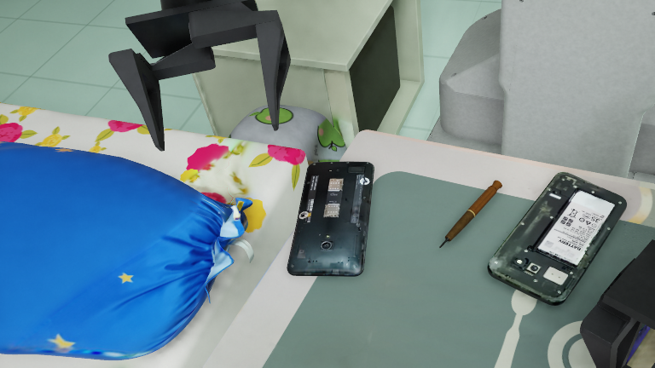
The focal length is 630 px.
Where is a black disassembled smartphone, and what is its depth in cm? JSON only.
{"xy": [342, 211], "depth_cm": 61.7}
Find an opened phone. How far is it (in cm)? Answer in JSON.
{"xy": [556, 240], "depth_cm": 55.5}
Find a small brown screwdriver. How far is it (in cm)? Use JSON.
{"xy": [493, 187], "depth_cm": 60.8}
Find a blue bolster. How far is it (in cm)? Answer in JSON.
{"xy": [121, 267], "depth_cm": 66.2}
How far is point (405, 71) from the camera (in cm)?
161.7
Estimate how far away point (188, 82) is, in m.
1.822
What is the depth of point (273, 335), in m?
0.541
